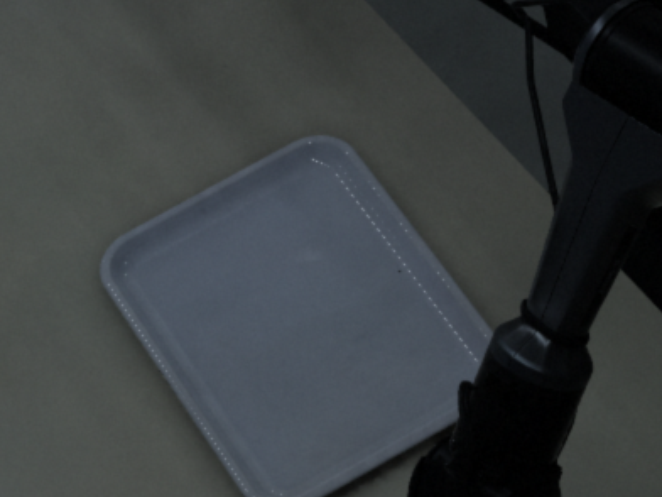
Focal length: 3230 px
Seen from the camera, the white tray seen at (352, 293) lies at a depth of two hundred sixteen centimetres.
In camera coordinates, the point at (215, 202) has a depth of two hundred twenty-one centimetres.
From the white tray seen at (352, 293) to the point at (401, 75) it is nineteen centimetres.
From where the picture was taken, the point at (624, 31) is about one hundred sixty-seven centimetres away.
The photo places the point at (152, 100) at a depth of two hundred twenty-nine centimetres.
